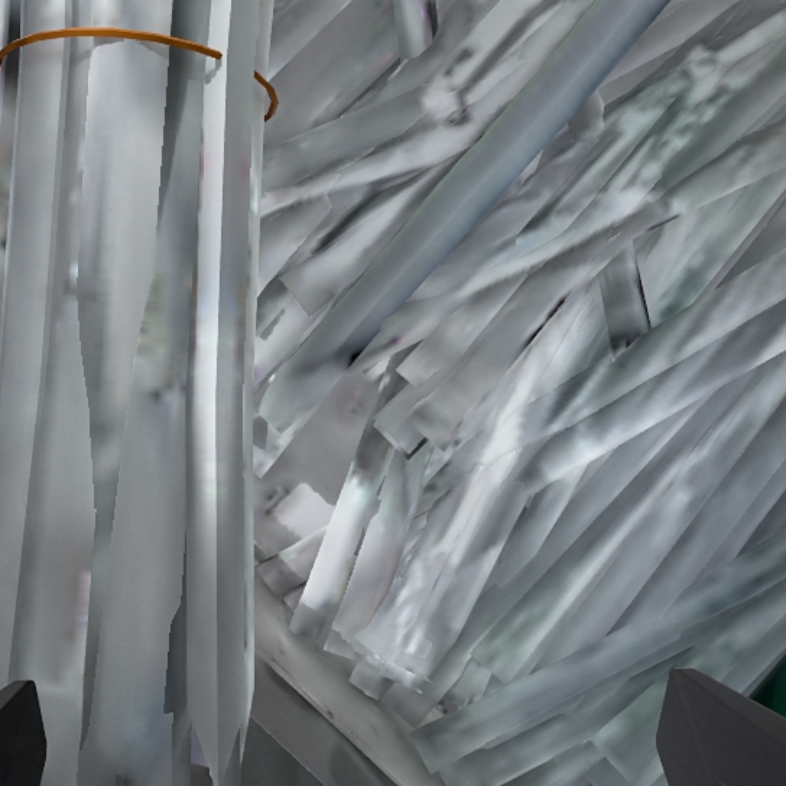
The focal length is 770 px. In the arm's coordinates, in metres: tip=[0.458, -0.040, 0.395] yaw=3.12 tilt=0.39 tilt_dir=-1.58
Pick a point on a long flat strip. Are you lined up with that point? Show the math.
Long flat strip: pixel (483, 161)
Spot straight below the gripper: (324, 482)
Offset right in the image ~ 0.070 m
Offset up in the image ~ 0.150 m
Image right, in the arm's axes = (cos(yaw), sin(yaw)) = (cos(3.12), sin(3.12)) = (-1.000, 0.022)
Image up, in the arm's axes = (-sin(yaw), cos(yaw)) = (-0.022, -1.000)
Move = offset right * image right + offset up * image up = 0.070 * (-1.000, 0.022) + 0.150 * (-0.022, -1.000) = (-0.073, -0.148) m
Goal = tip + move = (0.458, -0.040) + (-0.073, -0.148) = (0.385, -0.188) m
Length of the move = sqrt((-0.073)**2 + (-0.148)**2) = 0.165 m
Lined up (within 0.02 m)? 0.165 >= 0.02, so no
